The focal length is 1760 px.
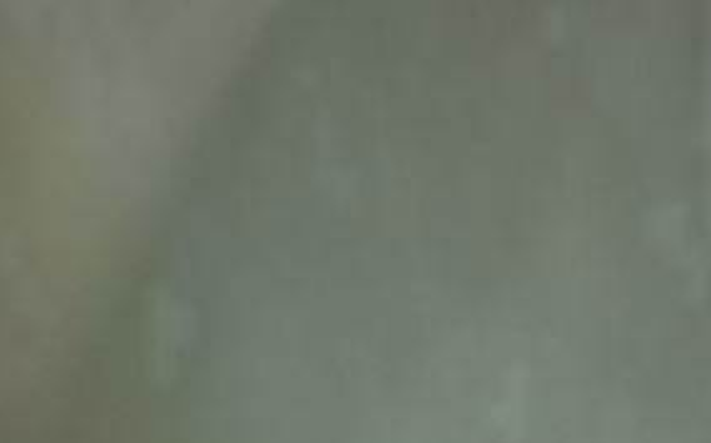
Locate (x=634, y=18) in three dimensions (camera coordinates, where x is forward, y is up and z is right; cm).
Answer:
(11.9, 1.4, 1.9)

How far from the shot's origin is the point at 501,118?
0.128 m

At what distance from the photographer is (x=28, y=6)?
10.3 centimetres

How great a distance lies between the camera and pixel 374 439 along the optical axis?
6.00 inches

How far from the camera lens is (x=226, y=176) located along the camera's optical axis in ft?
0.402

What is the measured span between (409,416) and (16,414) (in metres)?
0.046

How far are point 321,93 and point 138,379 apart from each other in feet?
0.080

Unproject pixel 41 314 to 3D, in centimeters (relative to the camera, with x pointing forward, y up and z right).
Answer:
(11.4, -0.6, -2.0)

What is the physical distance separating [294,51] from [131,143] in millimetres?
13

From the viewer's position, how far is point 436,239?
0.136 meters

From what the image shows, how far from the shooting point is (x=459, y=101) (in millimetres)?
126

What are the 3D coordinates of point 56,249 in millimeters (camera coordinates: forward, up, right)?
(114, -2, -19)

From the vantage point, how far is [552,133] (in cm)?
12.9

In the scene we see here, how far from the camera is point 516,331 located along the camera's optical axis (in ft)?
0.479

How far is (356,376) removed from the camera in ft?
0.477
